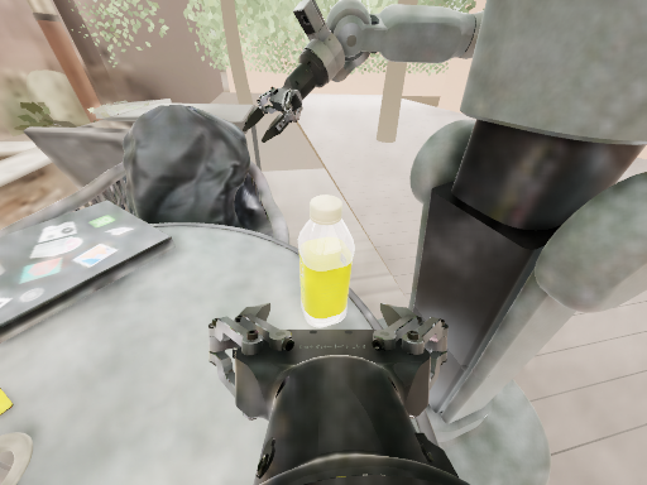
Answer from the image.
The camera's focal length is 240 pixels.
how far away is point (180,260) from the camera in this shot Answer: 42.8 centimeters
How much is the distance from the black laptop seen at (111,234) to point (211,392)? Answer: 36.9 centimeters
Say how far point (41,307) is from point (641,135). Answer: 65.0 centimeters
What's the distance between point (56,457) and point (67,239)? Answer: 35.8 centimeters
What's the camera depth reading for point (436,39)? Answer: 46.2 centimeters
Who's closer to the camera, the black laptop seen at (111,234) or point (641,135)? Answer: Point (641,135)
